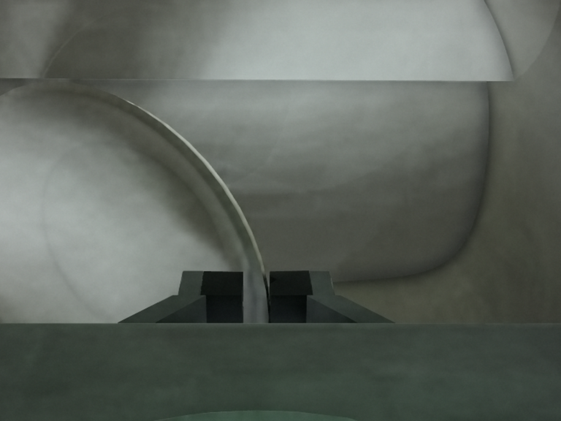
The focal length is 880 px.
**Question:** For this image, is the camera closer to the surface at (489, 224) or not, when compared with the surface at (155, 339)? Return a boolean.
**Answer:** False

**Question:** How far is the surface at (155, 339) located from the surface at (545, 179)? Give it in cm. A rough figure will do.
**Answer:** They're about 19 centimeters apart.

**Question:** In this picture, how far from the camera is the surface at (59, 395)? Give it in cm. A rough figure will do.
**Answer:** I'd estimate 14 centimeters.

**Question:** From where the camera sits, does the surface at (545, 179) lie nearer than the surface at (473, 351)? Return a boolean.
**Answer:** False

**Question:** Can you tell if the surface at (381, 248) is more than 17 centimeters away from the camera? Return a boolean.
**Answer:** True

